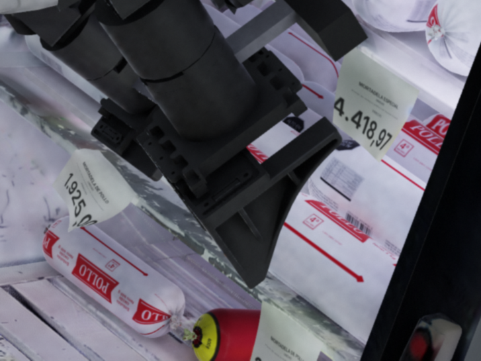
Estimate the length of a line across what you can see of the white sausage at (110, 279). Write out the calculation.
Real size ≈ 6.1 cm
Opposite edges: (96, 300), (131, 252)
Size in pixels = √((131 - 96)² + (300 - 252)²) = 59 px
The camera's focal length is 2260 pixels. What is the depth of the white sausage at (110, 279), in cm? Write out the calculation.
Depth = focal length · real size / size in pixels = 2260 · 6.1 / 59 = 233.7 cm
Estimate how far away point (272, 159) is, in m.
1.384
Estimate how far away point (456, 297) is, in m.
1.619
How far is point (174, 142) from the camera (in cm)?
140.0
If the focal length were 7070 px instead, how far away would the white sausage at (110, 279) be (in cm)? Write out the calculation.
Depth = focal length · real size / size in pixels = 7070 · 6.1 / 59 = 731.0 cm
